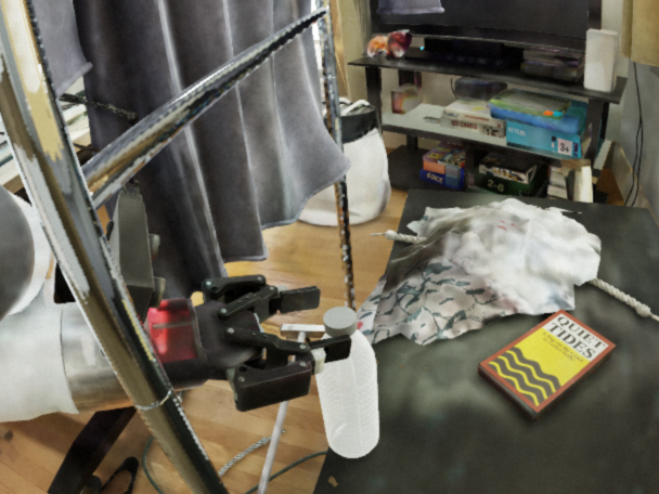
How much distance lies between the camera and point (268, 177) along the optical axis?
61.4cm

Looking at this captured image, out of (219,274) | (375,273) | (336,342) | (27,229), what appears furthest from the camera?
(375,273)

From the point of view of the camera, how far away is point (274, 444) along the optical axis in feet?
2.95

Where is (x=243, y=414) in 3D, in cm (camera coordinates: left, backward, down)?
(21.4, -111.3, 41.5)

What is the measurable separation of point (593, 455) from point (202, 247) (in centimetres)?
50.2

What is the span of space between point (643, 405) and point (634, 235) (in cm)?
43.6

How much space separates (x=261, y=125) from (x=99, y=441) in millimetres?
778

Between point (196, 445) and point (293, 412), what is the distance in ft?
2.90

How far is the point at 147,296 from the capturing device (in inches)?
10.40

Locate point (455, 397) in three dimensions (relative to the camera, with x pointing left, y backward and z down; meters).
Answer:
(-0.160, -0.562, 0.188)

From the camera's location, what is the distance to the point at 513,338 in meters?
0.63

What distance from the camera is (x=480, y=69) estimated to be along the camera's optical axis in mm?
1607

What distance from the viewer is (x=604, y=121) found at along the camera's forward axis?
64.48 inches

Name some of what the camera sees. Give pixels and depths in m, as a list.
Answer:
- water bottle (350, 397): 0.432 m
- yellow book (548, 365): 0.557 m
- cloth (544, 264): 0.679 m
- clothes rack (14, 68): 0.134 m

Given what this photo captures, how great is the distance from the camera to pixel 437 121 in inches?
75.56

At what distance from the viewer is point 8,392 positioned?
0.27 m

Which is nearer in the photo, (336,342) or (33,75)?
(33,75)

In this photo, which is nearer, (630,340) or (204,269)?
(204,269)
